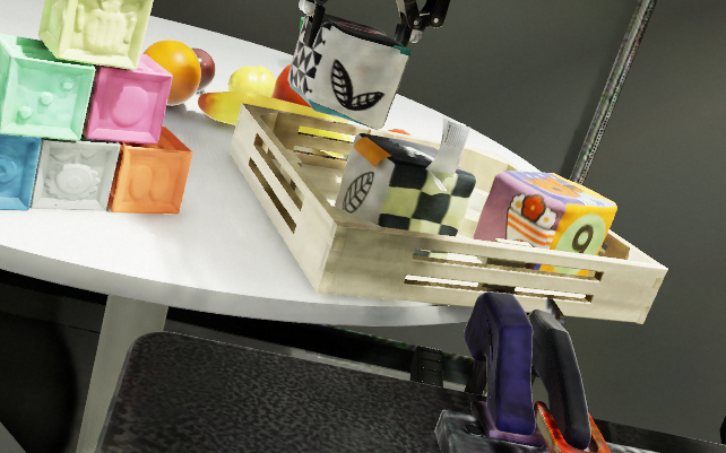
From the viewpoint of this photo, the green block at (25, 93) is 50.4 centimeters away.
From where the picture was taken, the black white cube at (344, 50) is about 68.6 centimeters away.
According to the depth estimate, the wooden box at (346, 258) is 54.9 centimeters from the camera.
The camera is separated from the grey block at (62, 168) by 54.5 centimeters.
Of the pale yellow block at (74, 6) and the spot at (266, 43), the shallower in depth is the pale yellow block at (74, 6).
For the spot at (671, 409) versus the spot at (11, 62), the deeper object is the spot at (671, 409).
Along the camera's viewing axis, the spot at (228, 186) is 70.0 centimeters out.
